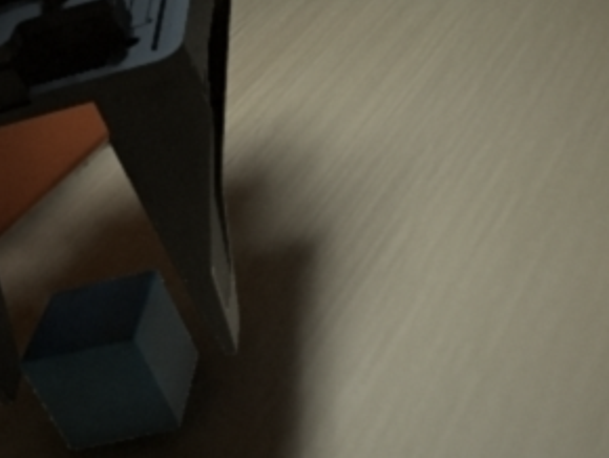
Pixel (101, 242) lies at roughly 37.2 cm from the camera.
From where the picture was taken, pixel (582, 448) is about 22.2 cm away.
In terms of distance to the camera, between pixel (307, 196) and the blue cube seen at (137, 362) the larger belongs to pixel (307, 196).
distance from the blue cube seen at (137, 362) to pixel (444, 343) is roughly 7.4 cm
The camera is separated from pixel (271, 53) by 47.1 cm.
